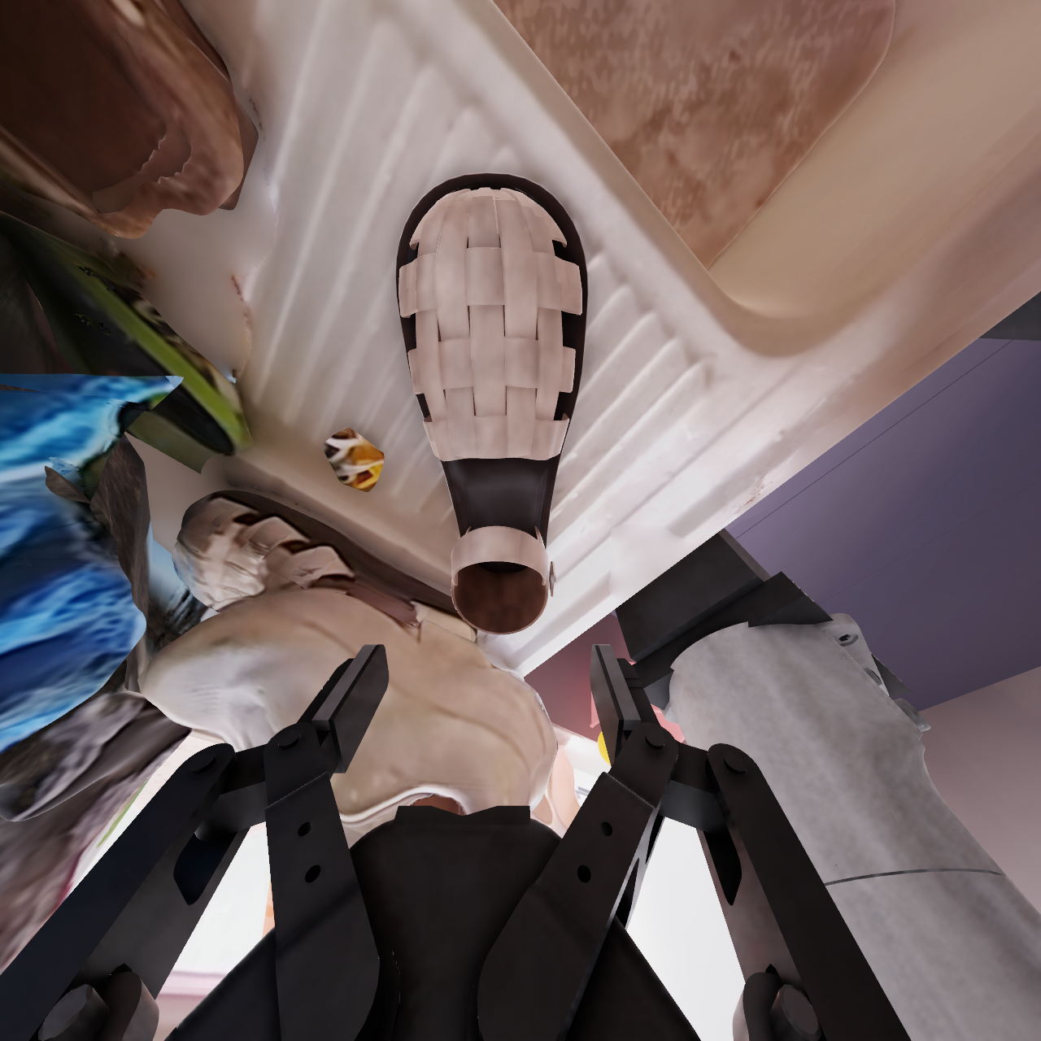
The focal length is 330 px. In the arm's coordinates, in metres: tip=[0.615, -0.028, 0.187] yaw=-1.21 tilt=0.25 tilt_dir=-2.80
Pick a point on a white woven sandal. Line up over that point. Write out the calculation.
White woven sandal: pixel (490, 305)
Where the gripper would land: (502, 519)
Gap right in the picture ≈ 0.000 m
Gap up in the picture ≈ 0.128 m
Picture right, in the arm's axes = (cos(yaw), sin(yaw)) = (cos(-1.21), sin(-1.21)) = (0.353, -0.936)
Picture up, in the arm's axes = (-sin(yaw), cos(yaw)) = (0.936, 0.353)
Move = gap right × picture right + gap up × picture up = 0.000 × (0.353, -0.936) + 0.128 × (0.936, 0.353) = (0.120, 0.045) m
Target = tip + move = (0.615, -0.028) + (0.120, 0.045) = (0.735, 0.017) m
Length of the move = √(0.120² + 0.045²) = 0.128 m
Lined up before moving (within 0.02 m)? 0.128 ≥ 0.02, so no
